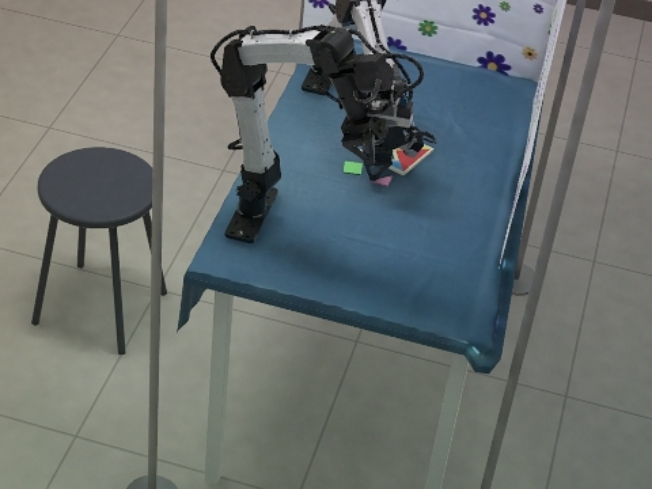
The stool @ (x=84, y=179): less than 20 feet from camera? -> yes
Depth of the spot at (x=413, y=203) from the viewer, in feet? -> It's roughly 11.2 feet from the lens.
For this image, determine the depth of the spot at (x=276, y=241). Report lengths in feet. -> 10.7 feet from the camera.
